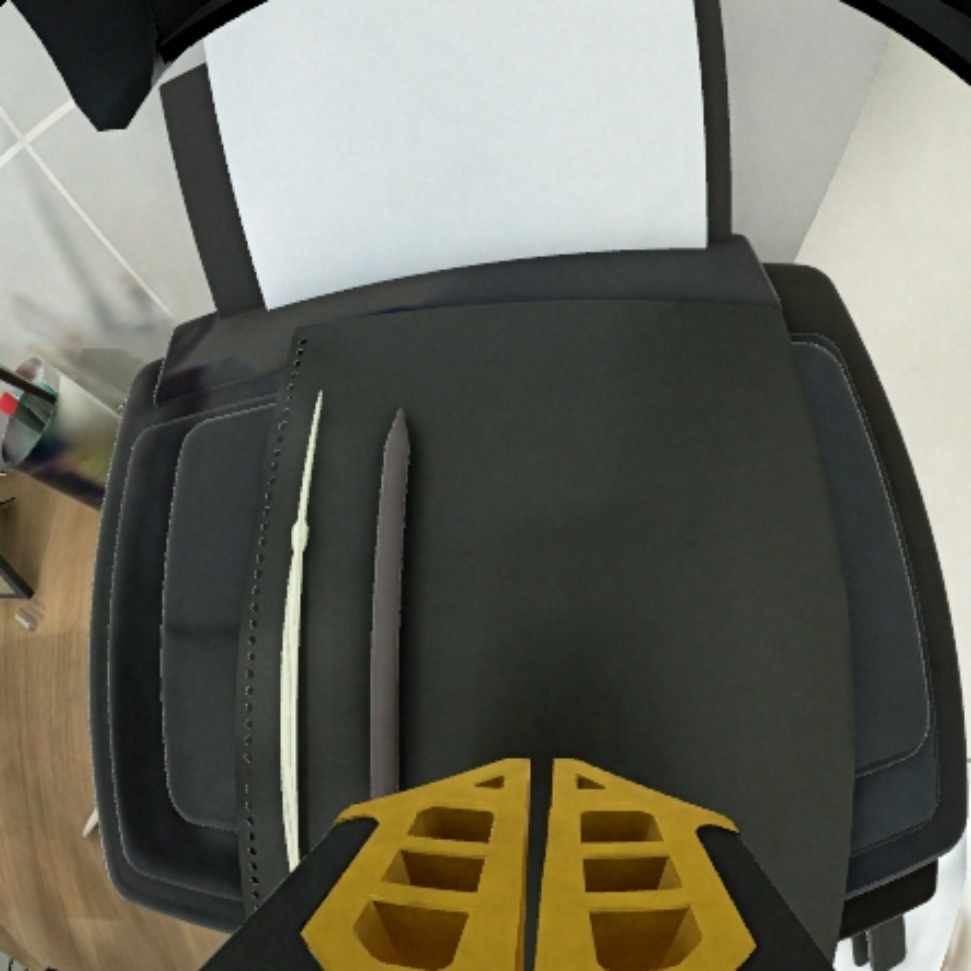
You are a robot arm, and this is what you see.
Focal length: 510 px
> In which direction and by how much should the end effector translate sideways to align with the long thin white strip at 288,671 in cm?
I'd say 8.4 centimetres left.
> In which direction and by how much should the end effector translate sideways to align with the dark stick at 380,779 in cm?
I'd say 4.8 centimetres left.
> In which direction and by how much should the end effector translate sideways to align with the black printer at 172,660 in cm?
I'd say 14.2 centimetres left.
> In which direction and by how much should the end effector translate sideways to align with pixel 367,378 in cm?
I'd say 7.2 centimetres left.
> In which direction and by how much should the end effector translate sideways to align with pixel 465,16 in cm?
I'd say 3.4 centimetres left.
> In which direction and by how much should the end effector translate sideways to align with pixel 654,652 in cm?
I'd say 3.2 centimetres right.
> What forward distance along the gripper's axis separates the fingertips from the dark stick at 380,779 in cm?
About 3.0 centimetres.
> In gripper-forward terms, how far away is the black printer at 172,660 from the tips in cm?
Approx. 5.6 centimetres.
